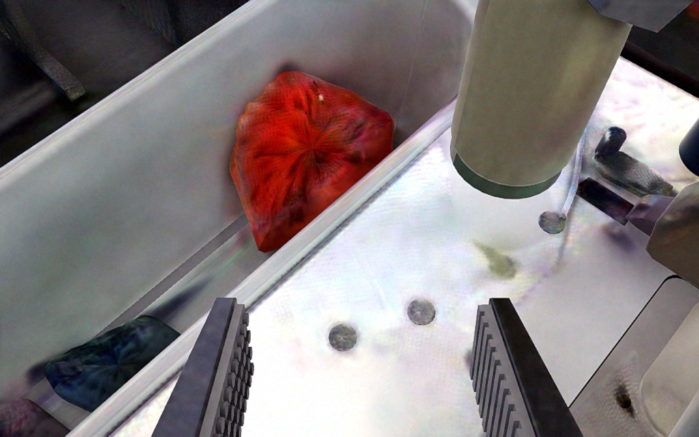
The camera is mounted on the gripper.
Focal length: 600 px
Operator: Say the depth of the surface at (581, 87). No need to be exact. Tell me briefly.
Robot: The camera sees the surface at (581, 87) at a depth of 15 cm.
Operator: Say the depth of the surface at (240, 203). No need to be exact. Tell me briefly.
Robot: The camera sees the surface at (240, 203) at a depth of 90 cm.
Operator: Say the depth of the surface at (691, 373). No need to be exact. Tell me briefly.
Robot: The camera sees the surface at (691, 373) at a depth of 42 cm.
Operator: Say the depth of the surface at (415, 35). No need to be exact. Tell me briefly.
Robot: The camera sees the surface at (415, 35) at a depth of 84 cm.
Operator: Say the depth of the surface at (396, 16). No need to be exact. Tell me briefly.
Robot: The camera sees the surface at (396, 16) at a depth of 85 cm.
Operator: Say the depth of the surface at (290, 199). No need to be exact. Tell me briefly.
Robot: The camera sees the surface at (290, 199) at a depth of 83 cm.
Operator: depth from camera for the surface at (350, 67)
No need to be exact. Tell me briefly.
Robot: The estimated depth of the surface at (350, 67) from the camera is 91 cm.
